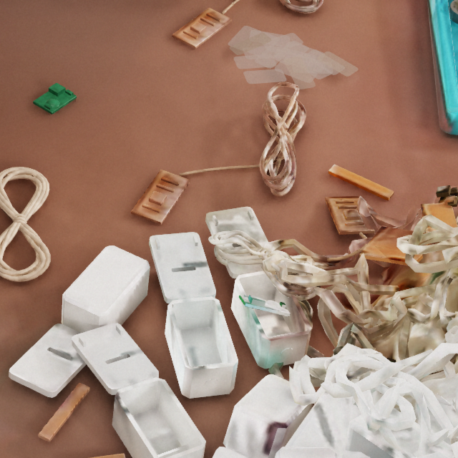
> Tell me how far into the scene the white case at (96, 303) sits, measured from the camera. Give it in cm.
44.5
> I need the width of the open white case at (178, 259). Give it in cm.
1.6
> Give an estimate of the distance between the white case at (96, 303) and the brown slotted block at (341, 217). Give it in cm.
9.1
